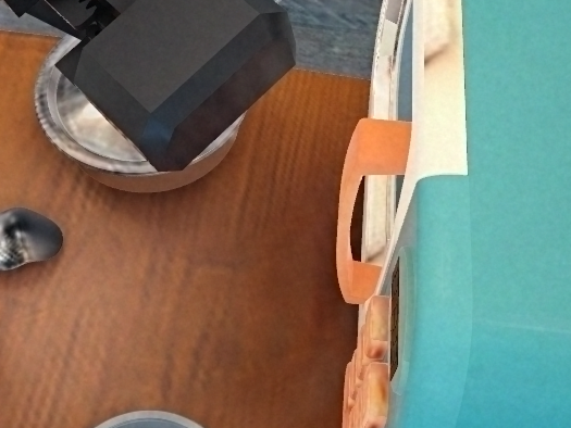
sensor-to-yellow-green handled scoop at (21, 237) distance	329 mm
sensor-to-spot at (72, 41) distance	363 mm
sensor-to-spot at (104, 375) distance	315 mm
sensor-to-spot at (486, 125) distance	195 mm
sensor-to-spot at (87, 299) distance	332 mm
sensor-to-spot at (456, 176) distance	187 mm
